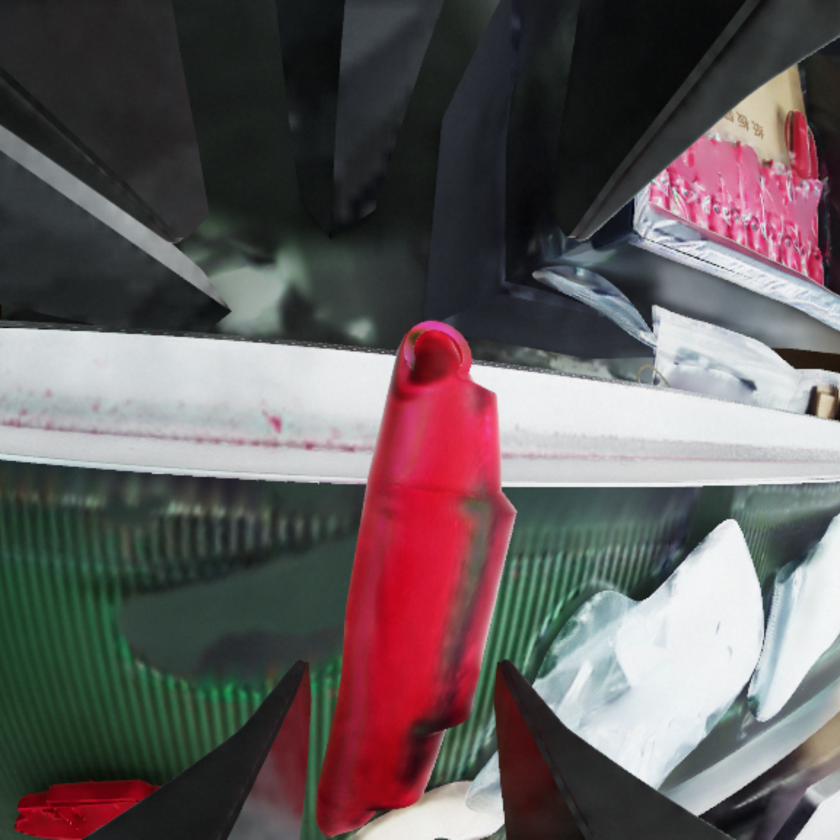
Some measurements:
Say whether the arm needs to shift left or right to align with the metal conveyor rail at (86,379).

left

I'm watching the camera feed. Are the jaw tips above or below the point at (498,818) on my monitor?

above

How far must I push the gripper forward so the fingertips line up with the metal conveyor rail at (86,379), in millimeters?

55mm

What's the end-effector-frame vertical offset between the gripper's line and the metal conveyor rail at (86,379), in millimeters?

72mm up

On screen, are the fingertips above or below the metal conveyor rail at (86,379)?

below

